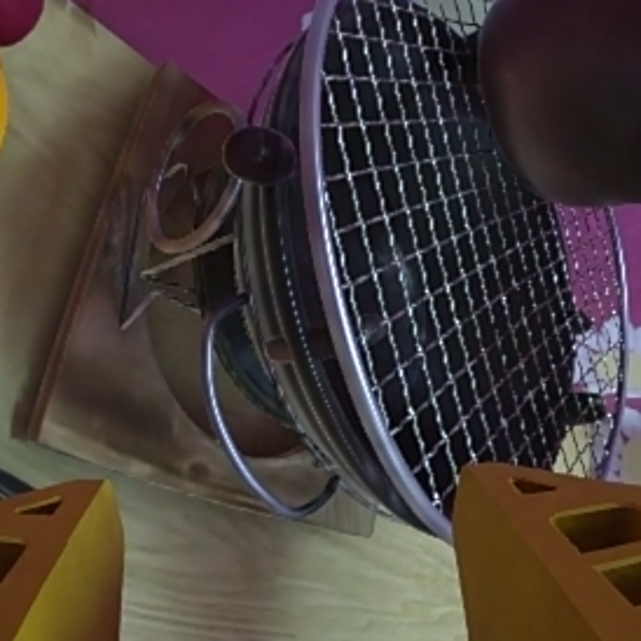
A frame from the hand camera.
From this vantage point, how far off is the point at <347, 447>?
=> I'd say 19.5cm.
Kindly provide the distance between the round wire grill at <309, 83> and the wire stand at <209, 324>.
=> I'd say 7.4cm.
The brown side handle teapot at <595, 40>: less than 40cm from camera? Write 1 for yes and 0 for no.
=> 1
